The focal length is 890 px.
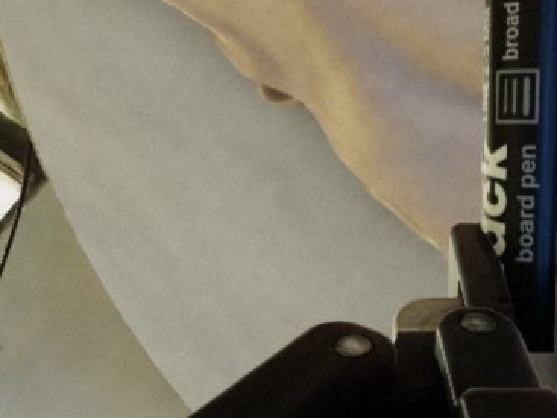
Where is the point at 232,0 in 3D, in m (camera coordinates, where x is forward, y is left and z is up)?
(0.269, 0.013, 0.063)

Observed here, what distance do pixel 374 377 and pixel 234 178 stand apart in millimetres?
270

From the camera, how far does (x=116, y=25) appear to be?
0.34m

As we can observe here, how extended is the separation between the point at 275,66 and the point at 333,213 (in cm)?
9.7

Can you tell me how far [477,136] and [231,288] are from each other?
21.4 cm

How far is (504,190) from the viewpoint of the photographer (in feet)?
0.50

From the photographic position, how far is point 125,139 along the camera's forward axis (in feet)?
1.29

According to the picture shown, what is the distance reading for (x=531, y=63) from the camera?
0.15 m

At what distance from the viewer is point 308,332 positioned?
12.3cm

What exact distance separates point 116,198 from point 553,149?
0.31 meters

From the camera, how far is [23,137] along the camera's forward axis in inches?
77.44

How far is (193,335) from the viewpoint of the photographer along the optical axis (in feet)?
1.72

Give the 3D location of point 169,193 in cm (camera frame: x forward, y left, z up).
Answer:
(41.3, 4.9, 0.7)

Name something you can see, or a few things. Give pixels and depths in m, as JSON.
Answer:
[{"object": "marker", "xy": [515, 187], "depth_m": 0.152}]

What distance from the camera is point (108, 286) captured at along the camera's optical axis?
52.3 cm
